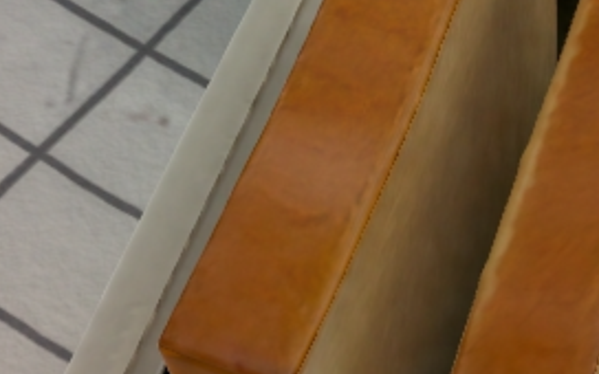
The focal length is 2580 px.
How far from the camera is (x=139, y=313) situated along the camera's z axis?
1.182 ft

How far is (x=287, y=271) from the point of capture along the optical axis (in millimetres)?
309

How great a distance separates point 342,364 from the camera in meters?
0.318

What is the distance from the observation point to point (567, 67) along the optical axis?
1.080 feet

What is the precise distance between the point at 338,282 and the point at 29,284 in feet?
0.862

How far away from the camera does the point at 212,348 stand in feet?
0.989

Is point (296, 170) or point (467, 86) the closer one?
point (296, 170)

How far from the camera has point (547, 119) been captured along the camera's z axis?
0.323m

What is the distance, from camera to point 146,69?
0.604 m

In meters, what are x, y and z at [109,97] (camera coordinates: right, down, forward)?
(-0.044, -0.021, 0.598)

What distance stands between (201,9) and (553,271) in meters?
0.317

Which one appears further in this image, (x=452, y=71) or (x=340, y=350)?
(x=452, y=71)

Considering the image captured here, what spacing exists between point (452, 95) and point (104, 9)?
0.919 feet

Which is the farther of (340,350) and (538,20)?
(538,20)

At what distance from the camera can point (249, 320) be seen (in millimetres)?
304

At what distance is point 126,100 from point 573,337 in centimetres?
30.9

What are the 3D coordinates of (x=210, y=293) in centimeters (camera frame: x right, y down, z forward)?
(-1.1, 1.3, 30.6)
